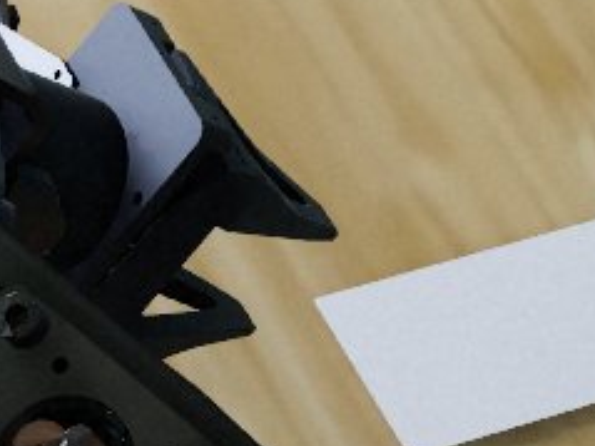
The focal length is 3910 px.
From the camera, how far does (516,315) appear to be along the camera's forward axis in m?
1.338

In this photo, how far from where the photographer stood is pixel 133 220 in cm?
115.3

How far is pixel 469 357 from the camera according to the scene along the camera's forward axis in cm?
132.2

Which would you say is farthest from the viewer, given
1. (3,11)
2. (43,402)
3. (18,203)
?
(3,11)

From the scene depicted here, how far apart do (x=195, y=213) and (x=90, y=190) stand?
3.4cm

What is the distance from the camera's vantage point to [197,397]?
52.4 centimetres

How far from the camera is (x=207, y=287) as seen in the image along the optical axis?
1250mm

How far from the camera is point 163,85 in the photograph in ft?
3.804

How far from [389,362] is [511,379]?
4.2 centimetres

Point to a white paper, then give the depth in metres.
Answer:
(461, 377), 1.316 metres

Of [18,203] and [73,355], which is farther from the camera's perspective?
[18,203]

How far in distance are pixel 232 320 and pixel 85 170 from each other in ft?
0.374

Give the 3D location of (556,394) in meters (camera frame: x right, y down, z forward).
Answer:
(0.087, 0.058, 1.314)

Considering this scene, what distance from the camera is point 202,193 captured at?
1160 millimetres

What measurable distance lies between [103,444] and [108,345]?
0.014m

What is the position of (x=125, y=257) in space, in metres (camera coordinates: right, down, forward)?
(-0.051, 0.010, 1.164)

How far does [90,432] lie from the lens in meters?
0.520
